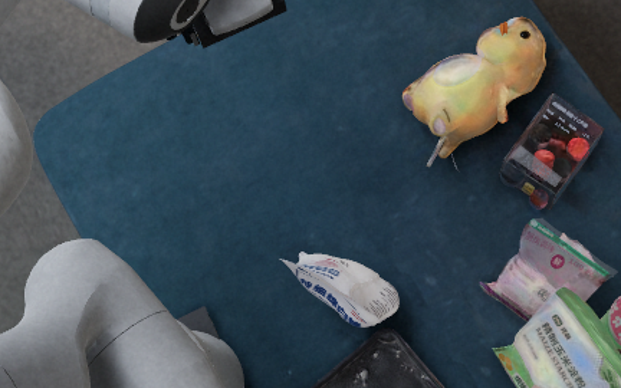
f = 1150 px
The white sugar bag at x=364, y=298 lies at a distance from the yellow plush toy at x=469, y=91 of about 1.0 feet.
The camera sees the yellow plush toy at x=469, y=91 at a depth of 4.8 feet.
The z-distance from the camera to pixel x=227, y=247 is 5.1 feet.
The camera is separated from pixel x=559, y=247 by 4.5 feet.
